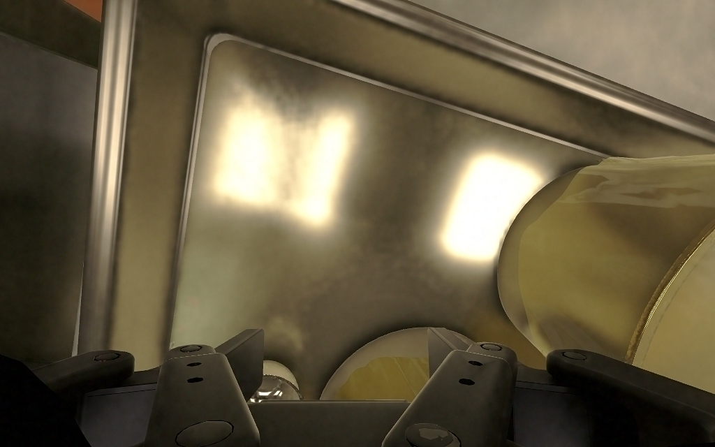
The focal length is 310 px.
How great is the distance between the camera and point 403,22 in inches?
6.15

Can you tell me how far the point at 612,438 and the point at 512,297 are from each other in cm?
17.3

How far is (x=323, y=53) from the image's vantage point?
0.192m

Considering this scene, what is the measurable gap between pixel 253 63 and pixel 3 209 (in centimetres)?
50.0

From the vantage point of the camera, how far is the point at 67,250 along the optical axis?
462mm

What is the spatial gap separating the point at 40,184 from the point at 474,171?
567mm

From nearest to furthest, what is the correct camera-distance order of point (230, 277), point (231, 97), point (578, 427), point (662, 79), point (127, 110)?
point (578, 427)
point (127, 110)
point (231, 97)
point (230, 277)
point (662, 79)

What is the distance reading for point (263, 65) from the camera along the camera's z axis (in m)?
0.194

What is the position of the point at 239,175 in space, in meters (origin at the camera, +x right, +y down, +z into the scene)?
(-0.079, -0.032, 0.207)

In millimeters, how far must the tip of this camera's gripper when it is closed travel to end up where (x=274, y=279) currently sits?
113

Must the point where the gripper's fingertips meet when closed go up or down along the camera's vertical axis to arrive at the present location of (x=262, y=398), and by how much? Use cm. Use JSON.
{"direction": "down", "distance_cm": 8.6}

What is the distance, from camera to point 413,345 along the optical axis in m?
0.230

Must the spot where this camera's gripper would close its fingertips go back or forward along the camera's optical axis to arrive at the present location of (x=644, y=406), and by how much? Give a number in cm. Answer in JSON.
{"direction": "back", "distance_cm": 7.6}

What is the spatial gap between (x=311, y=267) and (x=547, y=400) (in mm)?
178

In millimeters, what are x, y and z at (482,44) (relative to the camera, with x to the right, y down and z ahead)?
(66, -95, 165)

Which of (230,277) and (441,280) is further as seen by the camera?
(441,280)

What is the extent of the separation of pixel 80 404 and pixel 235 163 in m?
0.158

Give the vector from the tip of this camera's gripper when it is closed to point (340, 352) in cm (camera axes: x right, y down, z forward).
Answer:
(-0.9, 5.2, 12.3)

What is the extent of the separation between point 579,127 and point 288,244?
225 mm

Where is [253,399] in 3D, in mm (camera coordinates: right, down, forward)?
(-82, 138, 246)

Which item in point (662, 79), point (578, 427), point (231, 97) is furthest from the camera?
point (662, 79)

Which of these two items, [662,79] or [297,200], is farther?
[662,79]

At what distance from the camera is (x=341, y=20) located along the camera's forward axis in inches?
6.24

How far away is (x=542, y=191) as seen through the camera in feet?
0.786

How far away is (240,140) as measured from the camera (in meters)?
0.202

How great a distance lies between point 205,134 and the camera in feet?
0.649

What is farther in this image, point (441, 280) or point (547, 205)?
point (441, 280)
